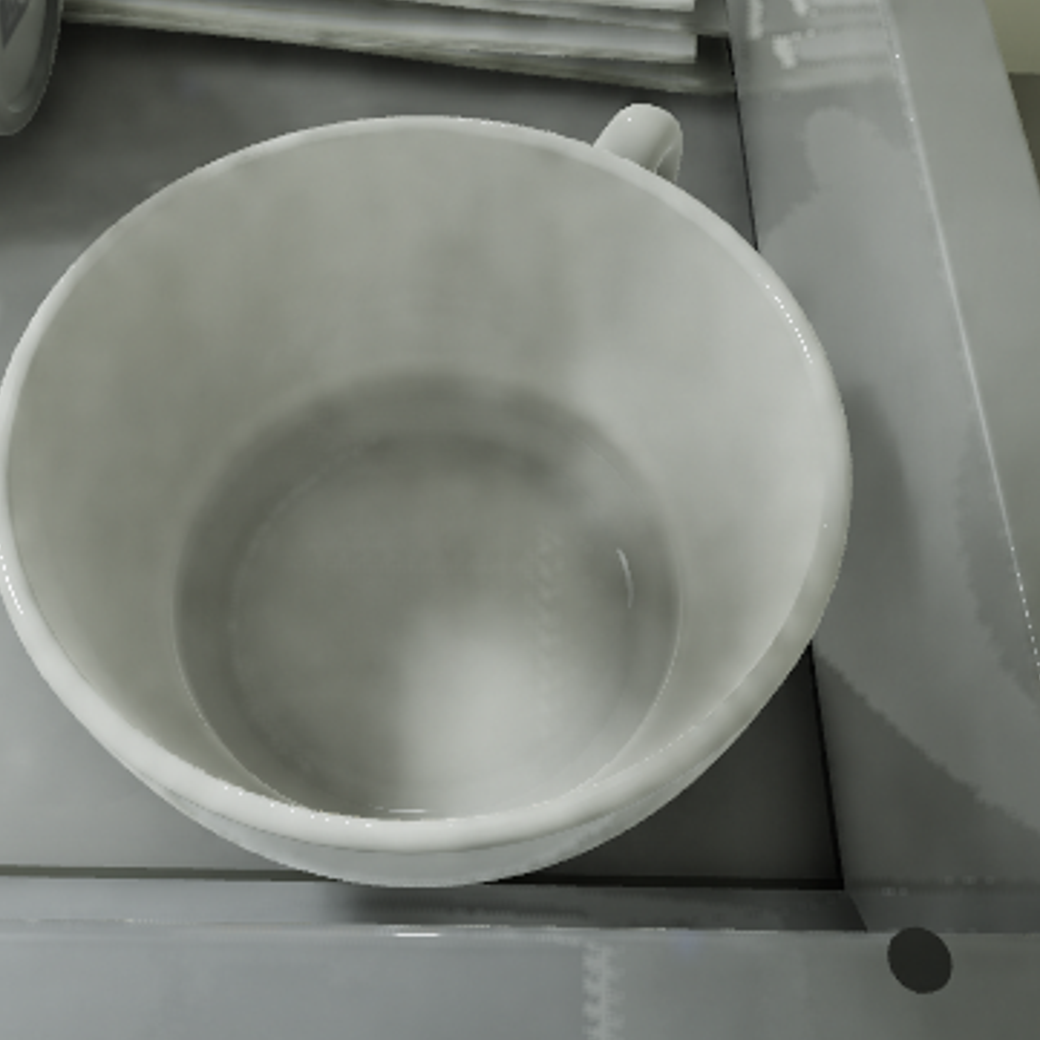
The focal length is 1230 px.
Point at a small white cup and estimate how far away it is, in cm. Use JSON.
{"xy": [309, 560], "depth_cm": 18.9}
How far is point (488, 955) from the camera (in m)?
0.102
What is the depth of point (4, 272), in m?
0.225
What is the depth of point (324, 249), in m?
0.176
